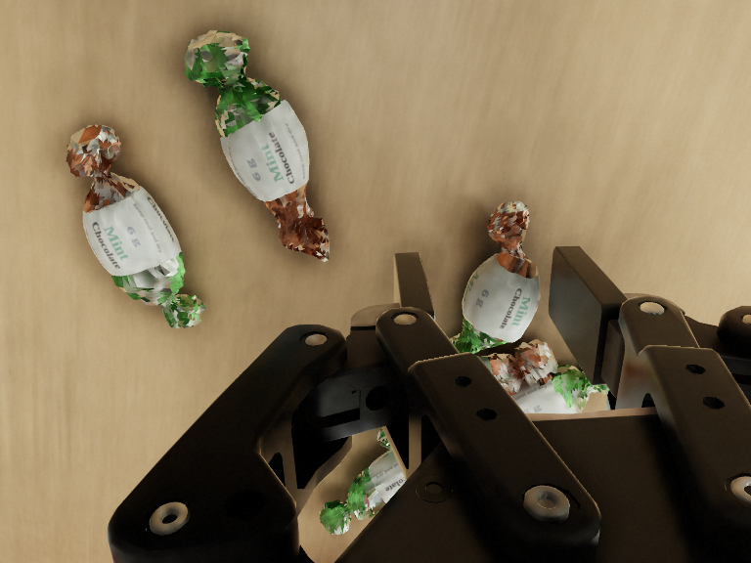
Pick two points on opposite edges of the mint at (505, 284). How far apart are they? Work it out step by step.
Real size ≈ 4.2 cm
Opposite edges: (484, 349), (528, 216)
Size in the image = sqrt((528 - 484)^2 + (349 - 216)^2) = 140 px
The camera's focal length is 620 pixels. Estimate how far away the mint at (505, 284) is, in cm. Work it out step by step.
Distance from the camera = focal length * real size / size in the image = 620 * 4.2 / 140 = 18.6 cm
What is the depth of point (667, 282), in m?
0.188
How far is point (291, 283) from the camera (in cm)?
18.6
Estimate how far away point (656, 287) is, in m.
0.189
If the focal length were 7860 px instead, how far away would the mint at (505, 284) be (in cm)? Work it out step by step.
Distance from the camera = focal length * real size / size in the image = 7860 * 4.2 / 140 = 235.8 cm
